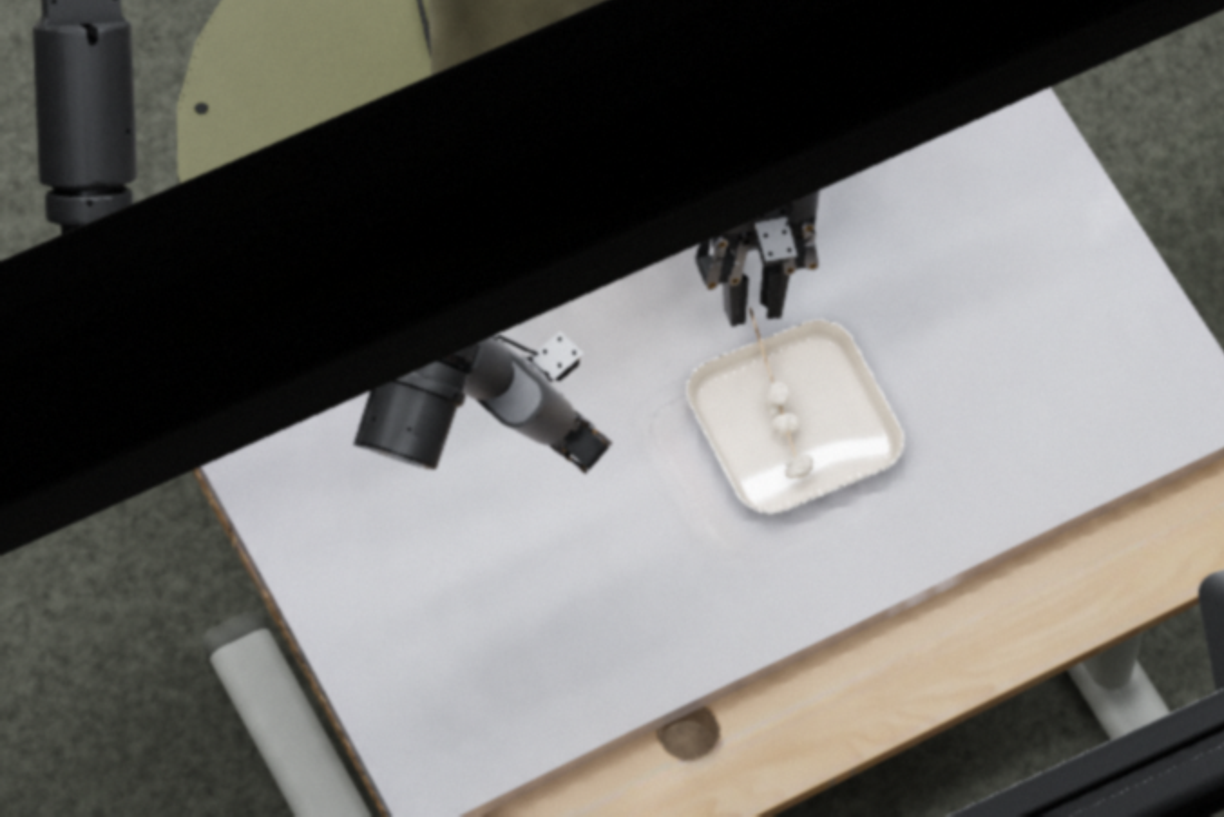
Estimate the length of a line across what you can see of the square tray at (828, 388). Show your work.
Real span: about 14.8 cm
Opposite edges: (713, 449), (876, 382)
Span in pixels = sqrt((876 - 713)^2 + (449 - 382)^2) = 176 px
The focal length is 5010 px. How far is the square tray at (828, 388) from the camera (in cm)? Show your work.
Depth = focal length * real span / span in pixels = 5010 * 14.8 / 176 = 421.3 cm
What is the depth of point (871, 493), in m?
4.13
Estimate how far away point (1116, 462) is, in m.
4.15
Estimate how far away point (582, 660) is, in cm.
405.2
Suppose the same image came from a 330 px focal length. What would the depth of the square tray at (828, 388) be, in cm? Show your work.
Depth = focal length * real span / span in pixels = 330 * 14.8 / 176 = 27.8 cm
